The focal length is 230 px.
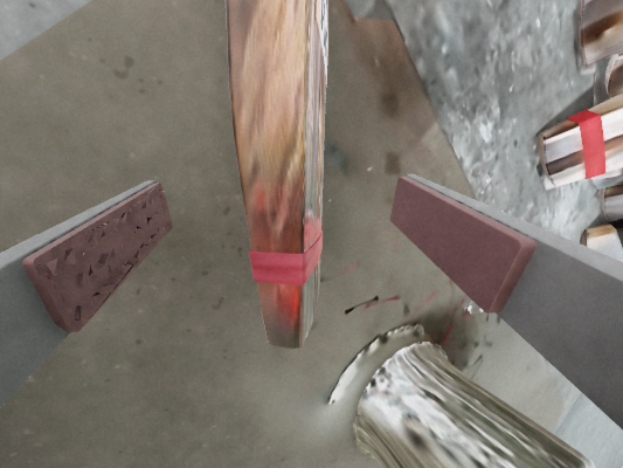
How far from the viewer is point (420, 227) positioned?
84mm

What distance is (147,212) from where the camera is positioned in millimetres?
75

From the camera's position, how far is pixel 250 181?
0.12m

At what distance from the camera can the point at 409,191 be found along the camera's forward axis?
9.0 cm

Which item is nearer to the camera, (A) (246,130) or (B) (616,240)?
(A) (246,130)

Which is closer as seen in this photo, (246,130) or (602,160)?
(246,130)

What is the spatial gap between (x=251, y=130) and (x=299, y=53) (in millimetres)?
40

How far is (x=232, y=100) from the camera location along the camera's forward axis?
0.11 m

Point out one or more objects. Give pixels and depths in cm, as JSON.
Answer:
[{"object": "cricket bat", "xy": [265, 52], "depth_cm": 10.8}]

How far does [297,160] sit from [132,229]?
2.98 inches

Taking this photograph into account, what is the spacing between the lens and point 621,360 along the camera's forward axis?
0.134 ft

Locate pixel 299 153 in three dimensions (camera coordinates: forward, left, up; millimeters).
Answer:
(114, 8, 40)

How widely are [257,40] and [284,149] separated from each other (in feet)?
0.17

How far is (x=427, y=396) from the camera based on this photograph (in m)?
0.32

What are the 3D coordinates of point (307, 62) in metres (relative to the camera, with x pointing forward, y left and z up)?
(0.111, 0.004, 0.081)

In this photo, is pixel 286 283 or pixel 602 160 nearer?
pixel 286 283

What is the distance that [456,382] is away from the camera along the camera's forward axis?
0.34m

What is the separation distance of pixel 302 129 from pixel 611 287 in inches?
4.16
